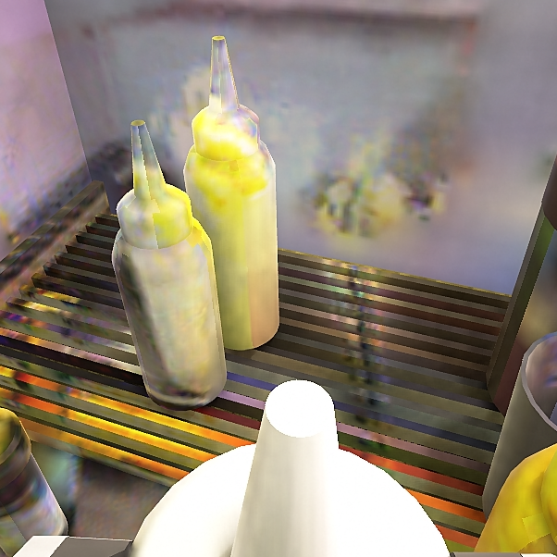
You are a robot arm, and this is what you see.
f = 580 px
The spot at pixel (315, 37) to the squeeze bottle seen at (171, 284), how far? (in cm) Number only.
32.2
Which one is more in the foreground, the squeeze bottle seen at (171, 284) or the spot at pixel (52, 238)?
squeeze bottle seen at (171, 284)
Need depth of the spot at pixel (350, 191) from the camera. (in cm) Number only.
59.5
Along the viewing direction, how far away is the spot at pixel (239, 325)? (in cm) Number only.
37.2
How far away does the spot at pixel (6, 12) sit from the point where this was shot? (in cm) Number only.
53.9
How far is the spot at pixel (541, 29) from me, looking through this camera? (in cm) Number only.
44.6
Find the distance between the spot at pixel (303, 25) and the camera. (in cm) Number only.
50.6
